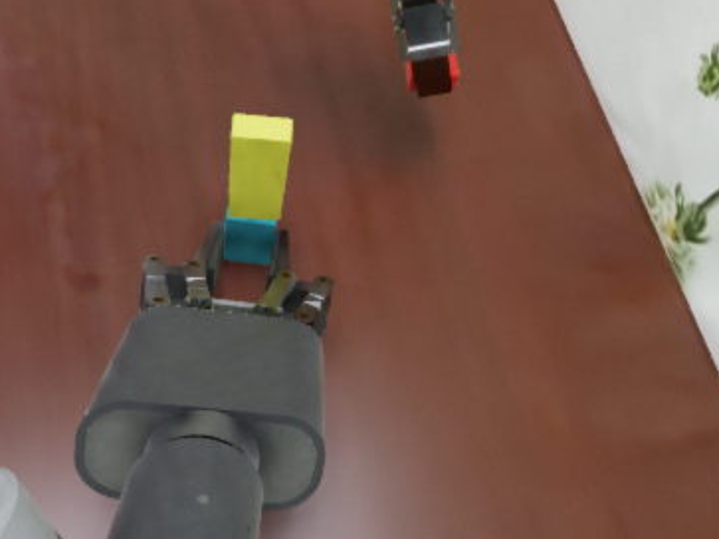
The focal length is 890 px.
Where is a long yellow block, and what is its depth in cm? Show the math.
Position in the image: (270, 149)
Edge pixels: (229, 165), (287, 170)
Apparent span = sqrt((287 - 229)^2 + (170 - 165)^2) = 58 px
Real span: about 2.8 cm
Distance = focal length * real span / apparent span = 890 * 2.8 / 58 = 43.0 cm
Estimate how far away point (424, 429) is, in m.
0.524
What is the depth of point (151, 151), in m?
0.572
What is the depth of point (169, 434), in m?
0.318
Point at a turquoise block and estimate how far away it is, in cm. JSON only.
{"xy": [260, 234], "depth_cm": 51.3}
